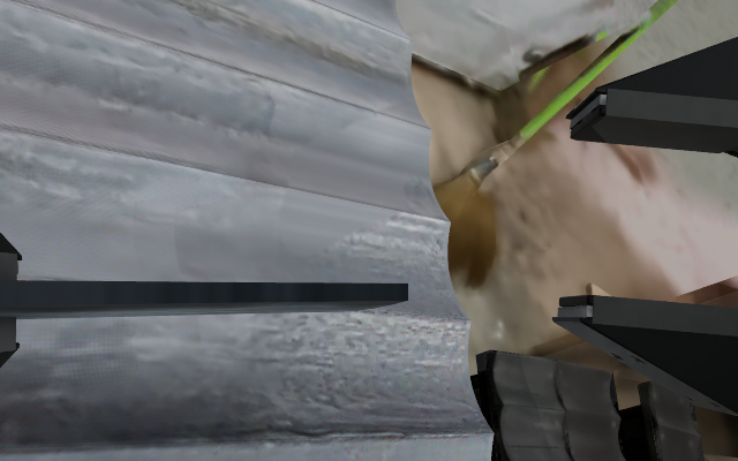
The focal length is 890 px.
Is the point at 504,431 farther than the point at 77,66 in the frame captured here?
Yes

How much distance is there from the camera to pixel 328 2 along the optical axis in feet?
1.683

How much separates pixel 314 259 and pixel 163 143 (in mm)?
93

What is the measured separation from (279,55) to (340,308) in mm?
293

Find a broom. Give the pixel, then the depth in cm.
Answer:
(462,203), 171.9 cm

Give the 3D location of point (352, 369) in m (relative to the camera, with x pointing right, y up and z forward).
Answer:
(-0.008, -0.067, 0.426)

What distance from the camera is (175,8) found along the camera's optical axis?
1.428 ft

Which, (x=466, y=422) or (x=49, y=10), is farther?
(x=466, y=422)

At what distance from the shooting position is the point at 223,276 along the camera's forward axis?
390 millimetres

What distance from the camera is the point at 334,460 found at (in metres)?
0.393

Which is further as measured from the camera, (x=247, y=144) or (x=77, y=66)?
(x=247, y=144)

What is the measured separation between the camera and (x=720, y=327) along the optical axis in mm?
188

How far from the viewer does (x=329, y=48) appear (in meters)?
0.505

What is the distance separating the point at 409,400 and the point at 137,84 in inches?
7.86

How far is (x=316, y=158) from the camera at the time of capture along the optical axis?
464mm

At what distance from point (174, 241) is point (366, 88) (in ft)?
0.583

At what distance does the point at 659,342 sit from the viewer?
0.188 m

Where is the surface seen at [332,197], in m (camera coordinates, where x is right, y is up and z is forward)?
(-0.018, 0.017, 0.449)
